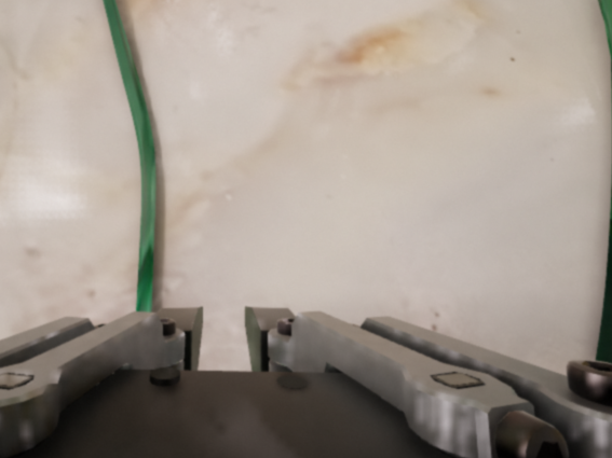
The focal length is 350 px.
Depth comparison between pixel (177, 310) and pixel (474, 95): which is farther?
Pixel (474, 95)

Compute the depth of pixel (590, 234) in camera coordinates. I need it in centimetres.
24.1 cm

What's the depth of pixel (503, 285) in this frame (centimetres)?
22.4 cm

